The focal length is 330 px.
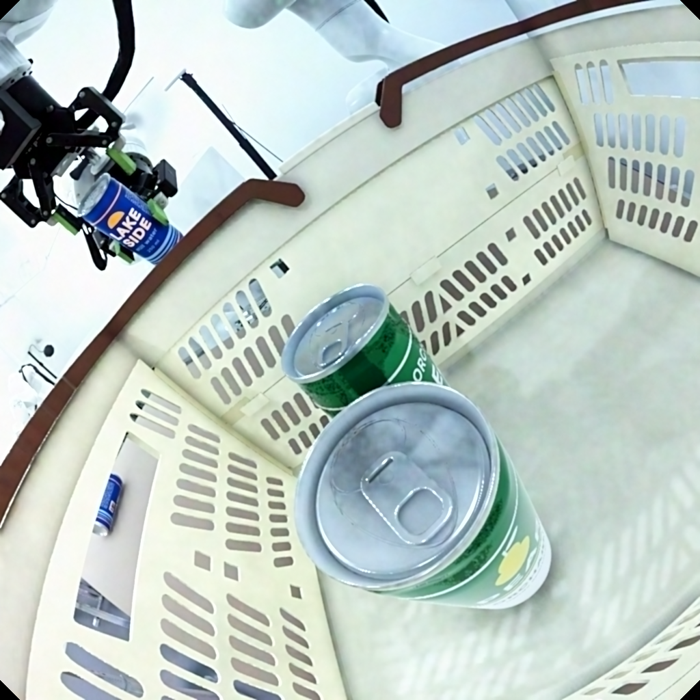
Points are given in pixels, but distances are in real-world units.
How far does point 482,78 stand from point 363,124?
0.092 metres

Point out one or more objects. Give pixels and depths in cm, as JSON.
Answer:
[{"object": "green drink can", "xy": [457, 511], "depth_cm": 5.8}, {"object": "cream basket", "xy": [545, 360], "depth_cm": 20.9}]

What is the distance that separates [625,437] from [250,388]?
241mm

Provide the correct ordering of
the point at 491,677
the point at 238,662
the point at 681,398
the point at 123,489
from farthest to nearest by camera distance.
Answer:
1. the point at 123,489
2. the point at 238,662
3. the point at 681,398
4. the point at 491,677

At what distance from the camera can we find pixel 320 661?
5.09 inches

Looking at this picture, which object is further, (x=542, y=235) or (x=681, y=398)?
(x=542, y=235)

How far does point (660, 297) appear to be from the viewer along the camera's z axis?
6.59 inches

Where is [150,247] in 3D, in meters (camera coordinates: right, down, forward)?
(-0.222, -0.114, 0.310)

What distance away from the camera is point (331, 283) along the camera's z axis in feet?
0.659

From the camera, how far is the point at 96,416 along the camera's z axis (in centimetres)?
13.2

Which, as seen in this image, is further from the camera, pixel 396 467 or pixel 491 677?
pixel 491 677

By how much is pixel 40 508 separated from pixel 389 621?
18.6 centimetres

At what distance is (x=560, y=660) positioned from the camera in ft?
0.270

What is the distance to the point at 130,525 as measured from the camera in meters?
0.421

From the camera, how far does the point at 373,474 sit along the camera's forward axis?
75 millimetres

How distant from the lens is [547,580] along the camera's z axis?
117 mm

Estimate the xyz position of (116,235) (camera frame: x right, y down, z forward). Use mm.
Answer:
(-245, -120, 274)

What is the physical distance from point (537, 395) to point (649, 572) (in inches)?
5.33
